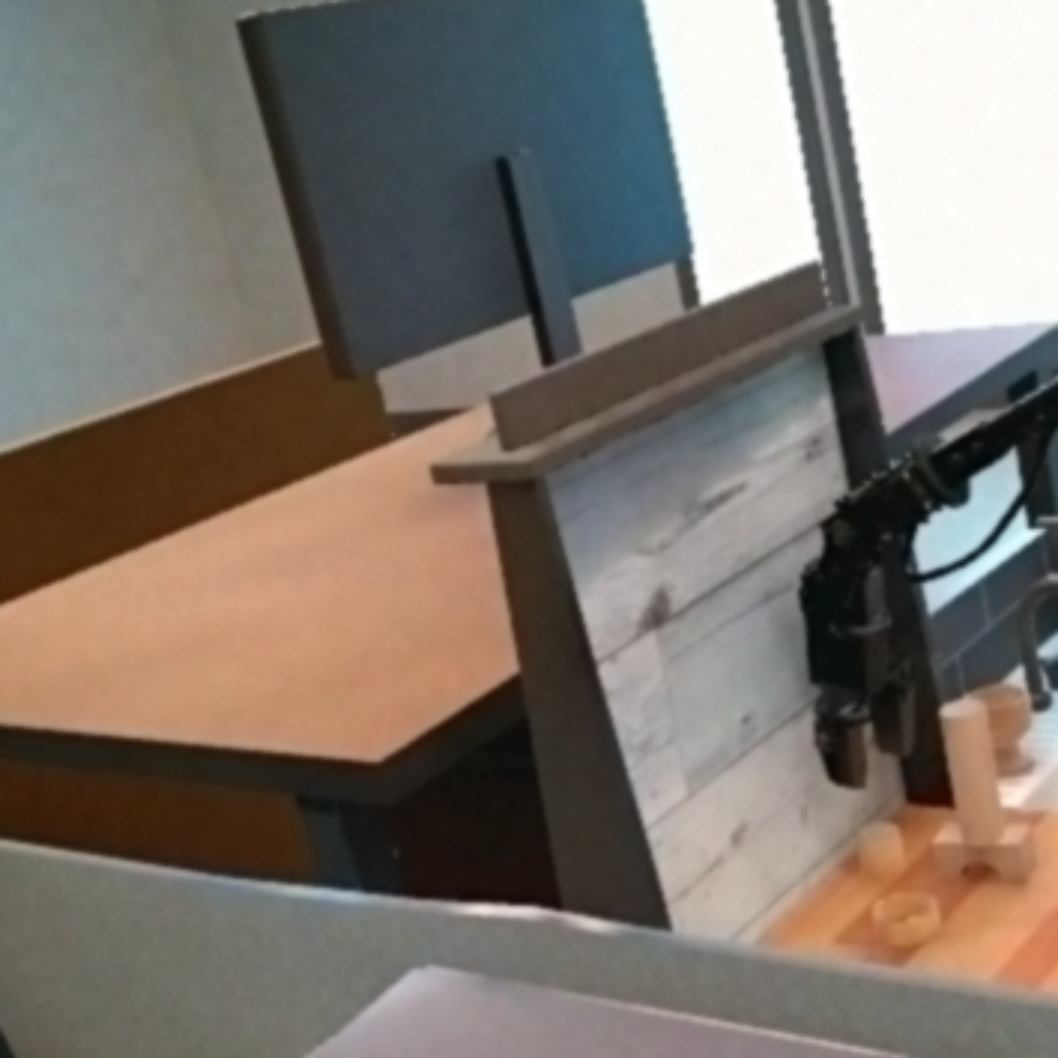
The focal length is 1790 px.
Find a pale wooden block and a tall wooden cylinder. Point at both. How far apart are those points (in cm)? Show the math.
Pale wooden block: at (954, 865), depth ≈ 116.7 cm
Tall wooden cylinder: at (966, 727), depth ≈ 112.2 cm
Offset across the image ≈ 9.3 cm
Depth offset = 116.7 - 112.2 = 4.5 cm
Straight-line distance = sqrt(offset across the image^2 + depth offset^2) = sqrt(9.3^2 + 4.5^2) = 10.3 cm
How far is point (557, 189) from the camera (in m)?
1.987
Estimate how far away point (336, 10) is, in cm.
172.4
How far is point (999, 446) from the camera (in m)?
1.035
